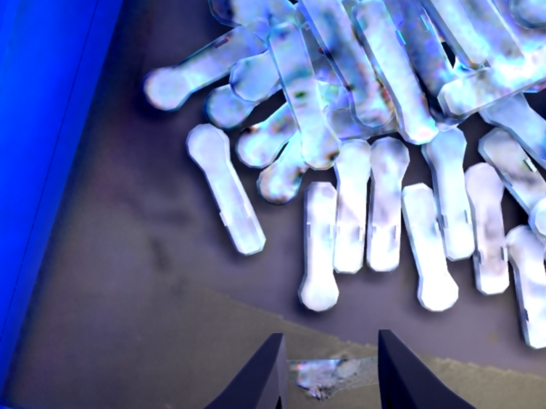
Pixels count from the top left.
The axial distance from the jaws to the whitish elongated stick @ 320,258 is 2.9cm.
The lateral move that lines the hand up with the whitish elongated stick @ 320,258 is 0.3cm to the left.
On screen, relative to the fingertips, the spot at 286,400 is lower.
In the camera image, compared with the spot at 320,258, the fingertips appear lower.
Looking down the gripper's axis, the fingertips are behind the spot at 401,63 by 3.5cm.
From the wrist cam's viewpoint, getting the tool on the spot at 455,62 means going up.
